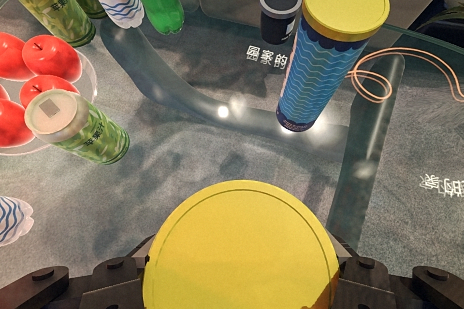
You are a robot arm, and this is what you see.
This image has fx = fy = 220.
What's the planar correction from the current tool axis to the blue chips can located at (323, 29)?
Right: 6.3cm / up: 14.6cm
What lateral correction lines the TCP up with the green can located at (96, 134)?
Left: 18.5cm
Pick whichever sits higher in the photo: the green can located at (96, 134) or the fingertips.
The green can located at (96, 134)
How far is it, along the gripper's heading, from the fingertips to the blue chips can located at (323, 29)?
6.9cm
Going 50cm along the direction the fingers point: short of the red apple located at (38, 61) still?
Nope
